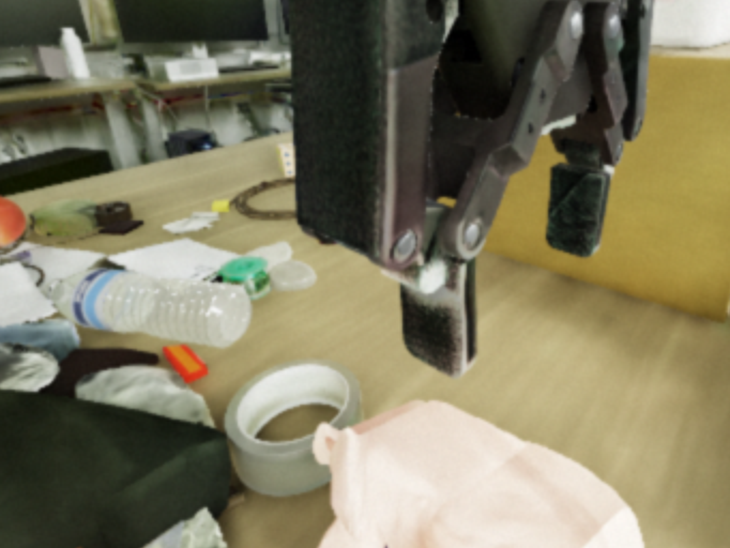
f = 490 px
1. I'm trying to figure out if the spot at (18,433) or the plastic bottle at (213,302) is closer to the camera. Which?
The spot at (18,433).
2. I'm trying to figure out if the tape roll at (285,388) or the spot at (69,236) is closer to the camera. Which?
The tape roll at (285,388).
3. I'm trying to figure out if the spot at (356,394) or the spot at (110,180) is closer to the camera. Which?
The spot at (356,394).
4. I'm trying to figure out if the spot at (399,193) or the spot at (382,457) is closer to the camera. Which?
The spot at (399,193).
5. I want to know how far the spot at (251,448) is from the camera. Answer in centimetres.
35.2 cm.
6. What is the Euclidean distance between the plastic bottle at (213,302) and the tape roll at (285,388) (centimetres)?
11.8 cm.
